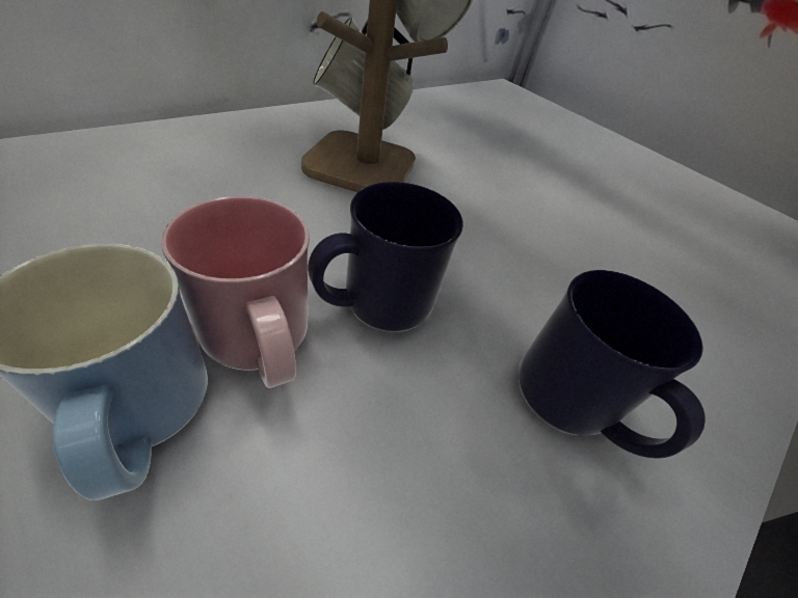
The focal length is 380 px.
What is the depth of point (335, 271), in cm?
35.3
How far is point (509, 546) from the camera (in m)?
0.22
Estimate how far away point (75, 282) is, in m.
0.21
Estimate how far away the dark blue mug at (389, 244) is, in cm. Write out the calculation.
Real span ≈ 11.3 cm
Edges: (355, 314), (419, 186)
Span in pixels = √((419 - 355)² + (314 - 186)²) = 143 px
Depth = focal length × real span / span in pixels = 380 × 11.3 / 143 = 30.0 cm
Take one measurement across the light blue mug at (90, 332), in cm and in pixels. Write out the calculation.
Real span ≈ 12.6 cm
Edges: (63, 248), (139, 485)
Span in pixels = √((139 - 63)² + (485 - 248)²) = 249 px
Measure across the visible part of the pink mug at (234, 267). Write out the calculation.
Real span ≈ 11.4 cm
Edges: (233, 368), (235, 196)
Span in pixels = √((235 - 233)² + (368 - 196)²) = 172 px
